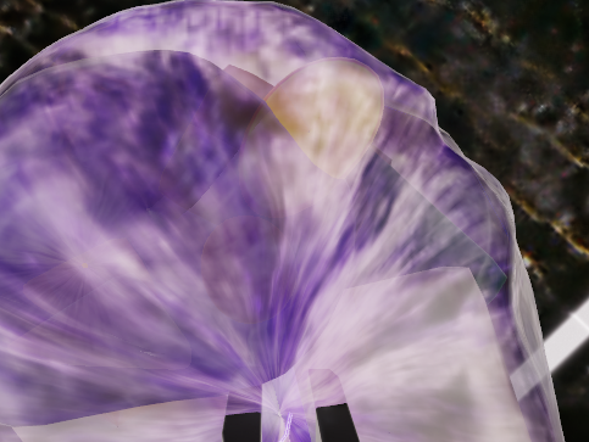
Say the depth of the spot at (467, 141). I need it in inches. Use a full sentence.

The distance from the camera to the spot at (467, 141) is 10.0 in.

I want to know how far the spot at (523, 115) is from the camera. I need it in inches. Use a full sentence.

From the viewpoint of this photo, the spot at (523, 115) is 10.0 in away.

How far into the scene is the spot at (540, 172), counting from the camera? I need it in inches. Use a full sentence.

The camera's distance to the spot at (540, 172) comes out to 10.2 in.

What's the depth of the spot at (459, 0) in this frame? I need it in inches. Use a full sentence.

The depth of the spot at (459, 0) is 9.6 in.

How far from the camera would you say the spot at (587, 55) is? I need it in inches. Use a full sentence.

From the lens, the spot at (587, 55) is about 9.9 in away.

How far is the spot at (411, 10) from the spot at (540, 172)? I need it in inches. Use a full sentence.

The estimated distance from the spot at (540, 172) to the spot at (411, 10) is 4.5 in.

